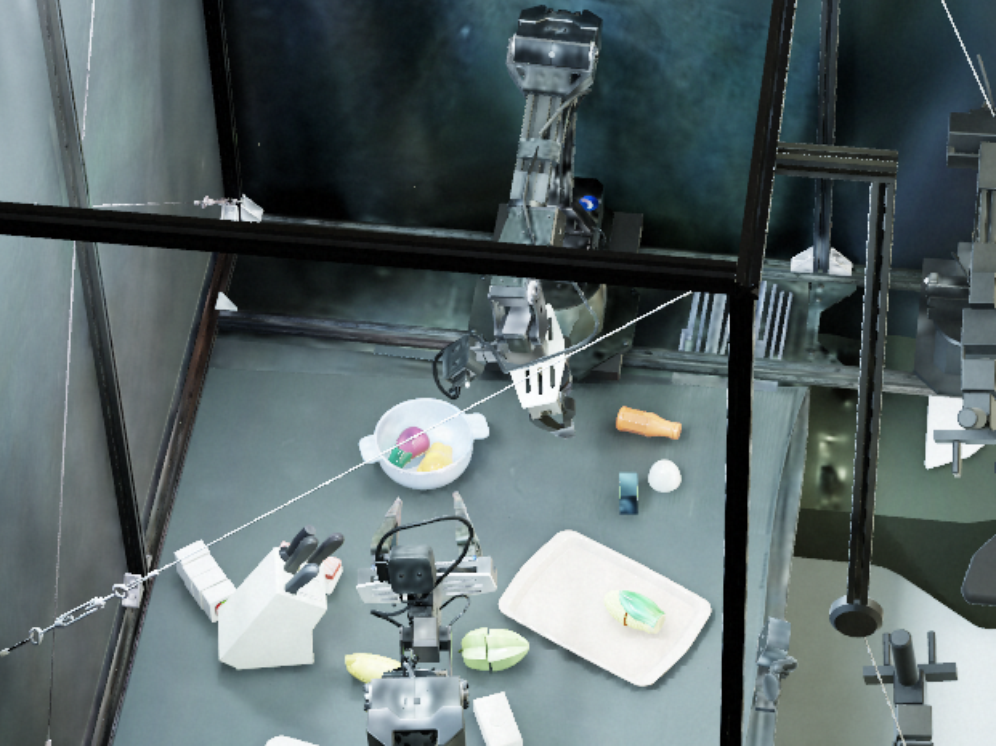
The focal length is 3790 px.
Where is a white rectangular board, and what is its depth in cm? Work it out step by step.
Location: (547, 600)
Edge pixels: (524, 564), (686, 651)
Span in pixels = sqrt((686 - 524)^2 + (651 - 564)^2) = 184 px
Actual span: about 22.5 cm
Depth = focal length * actual span / span in pixels = 3790 * 22.5 / 184 = 463.5 cm
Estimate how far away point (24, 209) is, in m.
3.12
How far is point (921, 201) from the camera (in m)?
4.73
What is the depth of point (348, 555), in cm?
450.2
